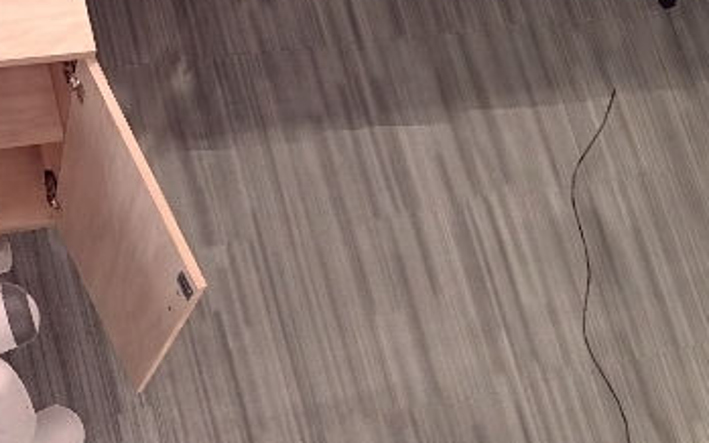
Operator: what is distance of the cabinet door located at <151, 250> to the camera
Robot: approximately 1.95 m
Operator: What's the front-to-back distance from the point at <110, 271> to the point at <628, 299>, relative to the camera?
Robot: approximately 0.76 m
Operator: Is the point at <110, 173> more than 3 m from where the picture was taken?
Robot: no
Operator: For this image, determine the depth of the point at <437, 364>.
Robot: approximately 2.81 m
